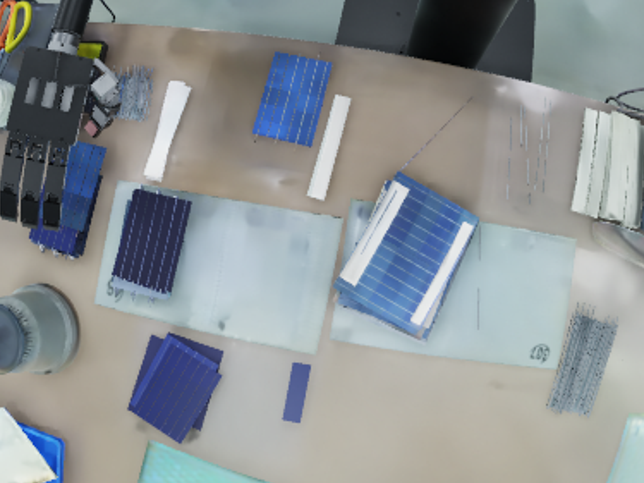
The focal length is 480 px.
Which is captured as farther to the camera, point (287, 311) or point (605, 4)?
point (605, 4)

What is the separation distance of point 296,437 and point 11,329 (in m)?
0.51

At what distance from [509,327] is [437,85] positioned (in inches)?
16.90

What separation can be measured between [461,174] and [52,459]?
3.092ft

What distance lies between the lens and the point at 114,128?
816 mm

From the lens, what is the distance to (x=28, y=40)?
72.6 cm

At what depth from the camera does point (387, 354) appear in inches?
30.80

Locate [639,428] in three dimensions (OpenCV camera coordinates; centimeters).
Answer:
(62.3, 36.9, 75.3)

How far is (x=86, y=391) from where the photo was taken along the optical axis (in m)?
0.80

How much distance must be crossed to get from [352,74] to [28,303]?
0.69 metres

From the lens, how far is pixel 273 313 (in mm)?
789

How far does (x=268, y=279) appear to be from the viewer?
2.598 feet

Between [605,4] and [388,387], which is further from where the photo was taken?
[605,4]

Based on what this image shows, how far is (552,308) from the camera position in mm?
771

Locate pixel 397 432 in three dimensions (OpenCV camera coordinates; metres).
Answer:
(0.136, 0.324, 0.776)

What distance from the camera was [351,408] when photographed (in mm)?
781
